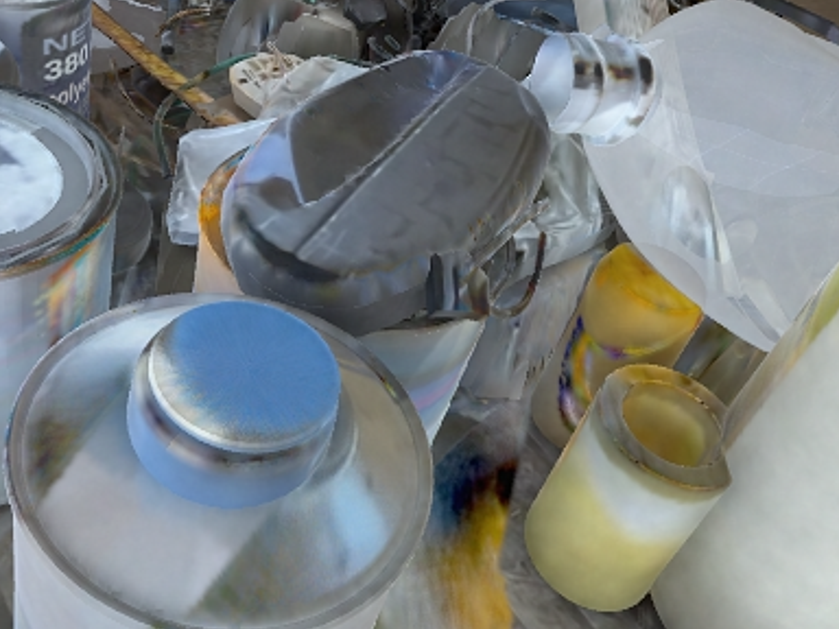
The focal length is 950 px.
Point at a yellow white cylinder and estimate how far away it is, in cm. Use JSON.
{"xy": [617, 481], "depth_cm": 33.5}
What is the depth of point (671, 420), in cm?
36.8
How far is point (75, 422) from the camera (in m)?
0.216
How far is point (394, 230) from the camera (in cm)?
28.7
